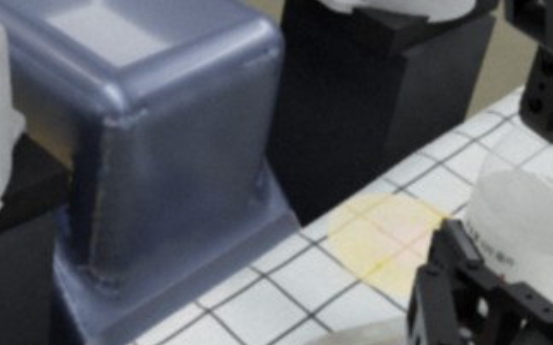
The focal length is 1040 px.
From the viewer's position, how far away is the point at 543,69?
0.374 m

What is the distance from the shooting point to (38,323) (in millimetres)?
669

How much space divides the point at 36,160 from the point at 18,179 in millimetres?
22

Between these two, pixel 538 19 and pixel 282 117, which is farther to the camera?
pixel 282 117

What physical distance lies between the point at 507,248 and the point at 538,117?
0.060m

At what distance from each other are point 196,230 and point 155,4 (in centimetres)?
18.8

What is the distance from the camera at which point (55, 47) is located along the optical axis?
0.728m

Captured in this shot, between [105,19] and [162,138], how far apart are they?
102 millimetres

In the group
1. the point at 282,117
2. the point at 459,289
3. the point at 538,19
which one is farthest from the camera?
the point at 282,117

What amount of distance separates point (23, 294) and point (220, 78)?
22.3 cm

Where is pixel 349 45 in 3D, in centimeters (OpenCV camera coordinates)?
(6.4, -11.1, 90.3)

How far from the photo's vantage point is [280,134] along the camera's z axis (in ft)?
3.293

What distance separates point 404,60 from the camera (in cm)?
86.7

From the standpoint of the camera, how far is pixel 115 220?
75.7cm

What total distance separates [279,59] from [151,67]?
0.130 metres

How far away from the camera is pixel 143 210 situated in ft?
2.542

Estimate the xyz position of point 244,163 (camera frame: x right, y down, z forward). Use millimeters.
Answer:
(-26, -7, 861)

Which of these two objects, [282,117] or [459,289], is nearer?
[459,289]

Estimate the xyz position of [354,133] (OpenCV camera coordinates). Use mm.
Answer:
(70, -36, 936)

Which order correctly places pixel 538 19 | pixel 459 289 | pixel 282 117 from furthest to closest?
pixel 282 117, pixel 459 289, pixel 538 19

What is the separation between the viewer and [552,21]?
33.5cm

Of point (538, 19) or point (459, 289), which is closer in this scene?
point (538, 19)

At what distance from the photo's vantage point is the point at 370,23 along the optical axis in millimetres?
858
